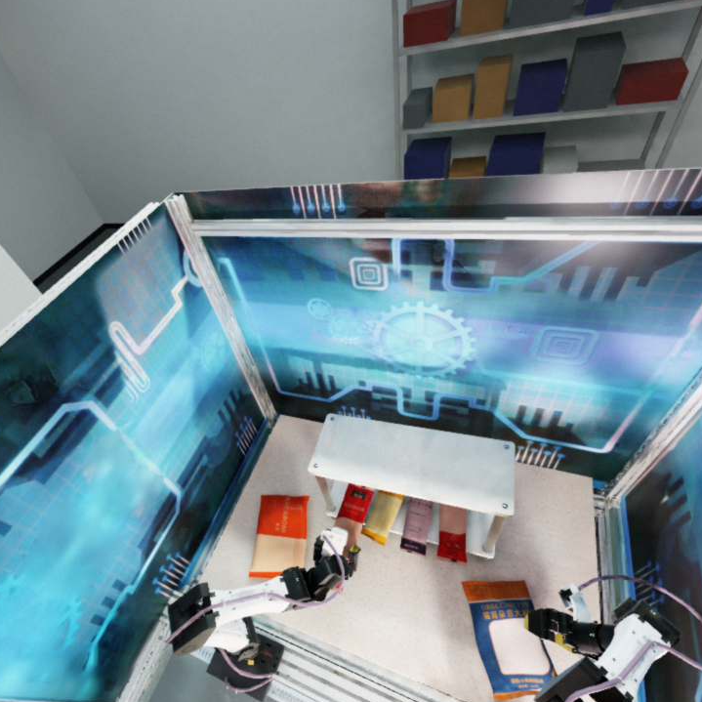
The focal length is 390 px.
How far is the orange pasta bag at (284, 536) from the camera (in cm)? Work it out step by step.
Physical size ≈ 16.6 cm
Edge pixels: (255, 534), (306, 539)
Size in pixels = √((306 - 255)² + (539 - 534)²) = 51 px
Depth = focal length × physical size / size in pixels = 390 × 16.6 / 51 = 126.9 cm
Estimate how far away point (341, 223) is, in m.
0.86
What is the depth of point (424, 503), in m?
1.20
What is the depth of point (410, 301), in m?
0.99
